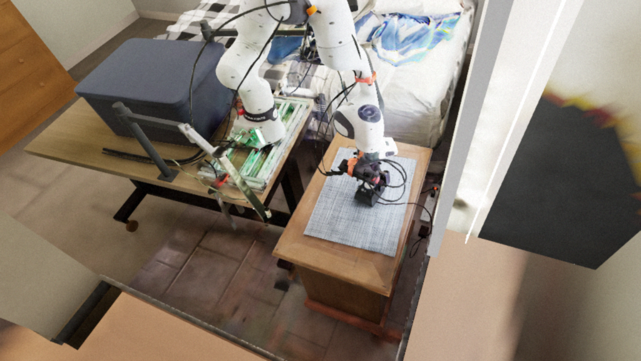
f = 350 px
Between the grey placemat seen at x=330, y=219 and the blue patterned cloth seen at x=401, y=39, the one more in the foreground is the grey placemat.
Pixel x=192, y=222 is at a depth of 2.16 meters.
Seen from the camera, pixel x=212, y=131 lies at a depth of 1.48 meters.
